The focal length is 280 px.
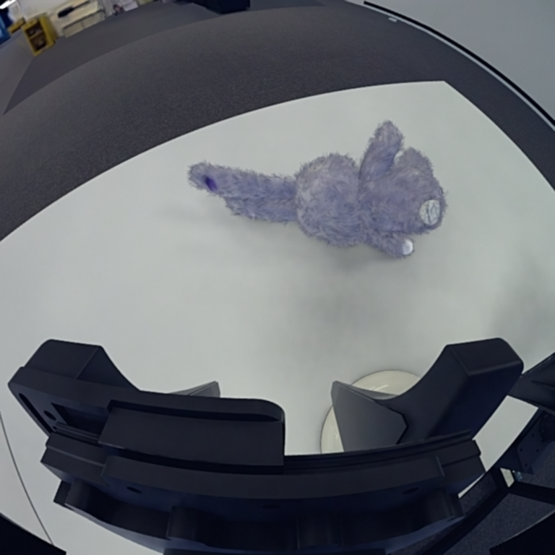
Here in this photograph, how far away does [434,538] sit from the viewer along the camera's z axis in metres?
0.732

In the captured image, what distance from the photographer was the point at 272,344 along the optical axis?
0.354 meters

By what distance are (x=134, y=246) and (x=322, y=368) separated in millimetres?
335

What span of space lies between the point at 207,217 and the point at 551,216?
2.697ft

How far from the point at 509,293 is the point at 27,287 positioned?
34.38 inches

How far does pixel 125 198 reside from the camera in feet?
1.452

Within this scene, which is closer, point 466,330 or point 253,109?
point 466,330

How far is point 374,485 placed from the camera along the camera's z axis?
28mm

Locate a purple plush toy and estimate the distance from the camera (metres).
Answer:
(405,199), 0.315 metres

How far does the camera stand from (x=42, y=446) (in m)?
0.273

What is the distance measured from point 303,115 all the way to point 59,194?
1715 mm

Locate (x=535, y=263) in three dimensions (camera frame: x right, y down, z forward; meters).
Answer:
(0.539, -0.029, 0.413)

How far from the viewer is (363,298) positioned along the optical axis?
0.380m

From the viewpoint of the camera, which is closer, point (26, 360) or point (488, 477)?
point (26, 360)

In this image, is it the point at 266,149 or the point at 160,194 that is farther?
the point at 266,149

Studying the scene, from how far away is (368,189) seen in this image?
0.332 metres

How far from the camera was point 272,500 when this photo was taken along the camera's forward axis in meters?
0.028

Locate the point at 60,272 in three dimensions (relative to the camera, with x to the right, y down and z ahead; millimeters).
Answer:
(-374, -9, 385)
